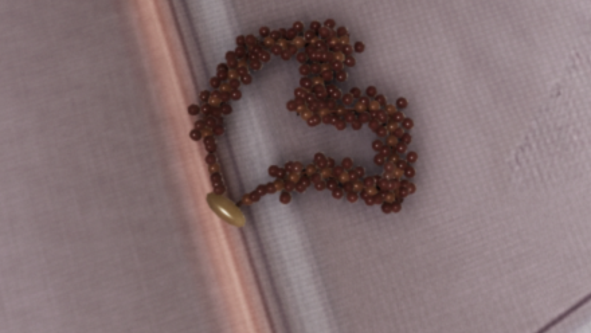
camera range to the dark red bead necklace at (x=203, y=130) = 12.0 centimetres.
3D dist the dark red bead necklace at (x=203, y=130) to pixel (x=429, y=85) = 4.9 centimetres.
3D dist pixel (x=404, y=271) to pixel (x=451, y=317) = 1.3 centimetres.
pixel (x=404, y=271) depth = 11.8 centimetres.
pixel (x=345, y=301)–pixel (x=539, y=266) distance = 4.1 centimetres.
